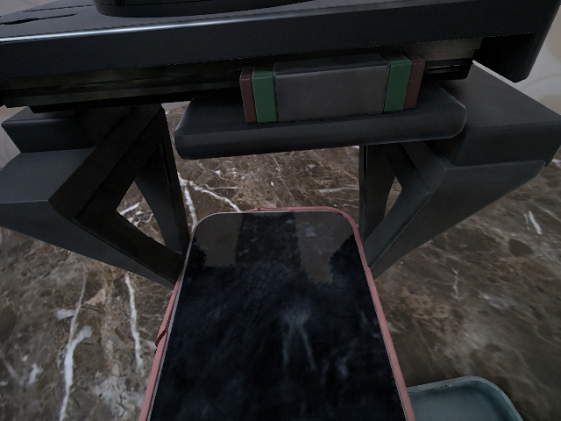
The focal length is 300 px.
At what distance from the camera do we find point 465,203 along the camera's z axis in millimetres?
67

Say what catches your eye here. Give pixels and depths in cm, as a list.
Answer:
- pink phone case [392, 354]: 9.1 cm

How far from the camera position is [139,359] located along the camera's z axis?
0.623 feet

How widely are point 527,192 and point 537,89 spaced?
0.223 m

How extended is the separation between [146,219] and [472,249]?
28.4 cm

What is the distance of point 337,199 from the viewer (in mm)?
283

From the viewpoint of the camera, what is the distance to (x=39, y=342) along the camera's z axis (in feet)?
0.677

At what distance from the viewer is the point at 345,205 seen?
0.275 meters

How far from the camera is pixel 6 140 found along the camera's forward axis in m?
0.448

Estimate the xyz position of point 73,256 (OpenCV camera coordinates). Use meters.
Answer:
(-0.184, 0.041, 0.265)

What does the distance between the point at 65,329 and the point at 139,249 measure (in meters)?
0.179

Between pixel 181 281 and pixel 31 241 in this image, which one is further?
pixel 31 241

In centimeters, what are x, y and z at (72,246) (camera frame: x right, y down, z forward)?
(-5.4, 0.9, 7.8)

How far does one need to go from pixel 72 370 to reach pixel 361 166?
21.5cm

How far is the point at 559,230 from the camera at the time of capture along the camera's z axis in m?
0.228

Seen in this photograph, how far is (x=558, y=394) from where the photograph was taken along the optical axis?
0.152m

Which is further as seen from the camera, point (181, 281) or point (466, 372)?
point (466, 372)

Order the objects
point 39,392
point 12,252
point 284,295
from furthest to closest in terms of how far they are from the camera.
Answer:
point 12,252 → point 39,392 → point 284,295
